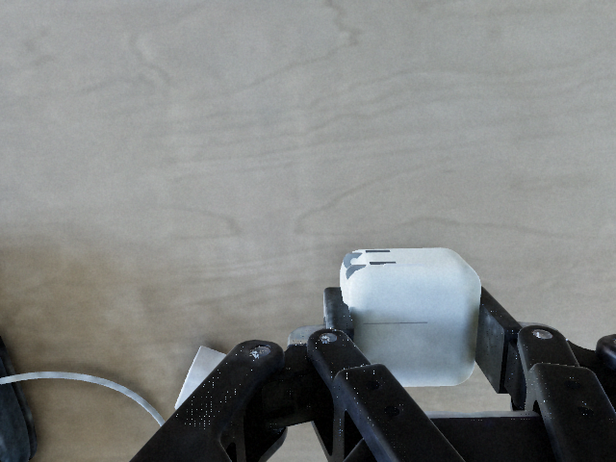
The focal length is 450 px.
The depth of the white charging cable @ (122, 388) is 23 centimeters.
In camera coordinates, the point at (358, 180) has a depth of 21 centimeters.
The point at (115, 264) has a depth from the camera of 22 centimeters.
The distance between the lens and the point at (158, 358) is 23 centimeters.
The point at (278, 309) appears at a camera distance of 22 centimeters.
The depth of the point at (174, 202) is 21 centimeters.
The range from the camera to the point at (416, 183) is 21 centimeters.
